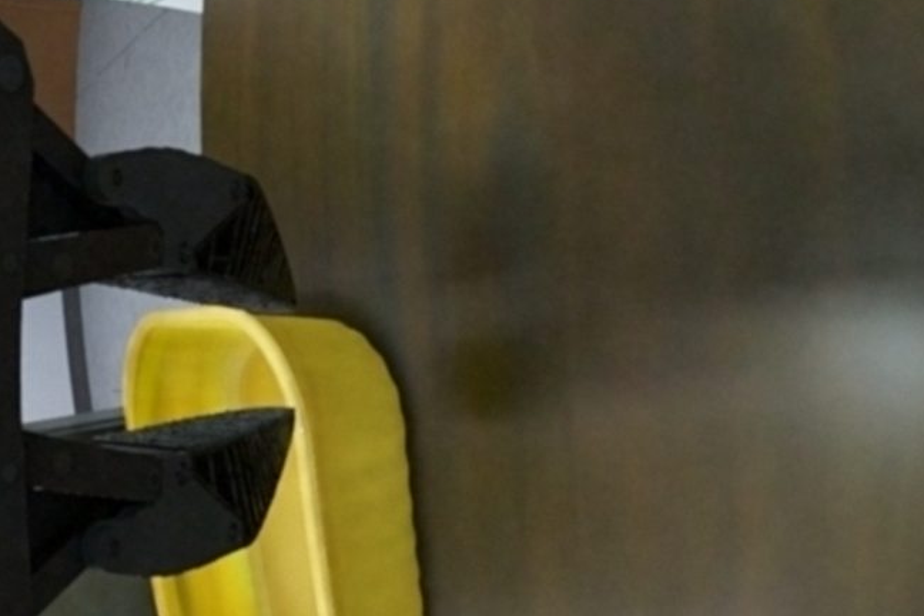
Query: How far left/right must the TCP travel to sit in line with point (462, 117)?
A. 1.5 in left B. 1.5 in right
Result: B.
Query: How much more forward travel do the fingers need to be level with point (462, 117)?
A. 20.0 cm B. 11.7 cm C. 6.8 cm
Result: C.
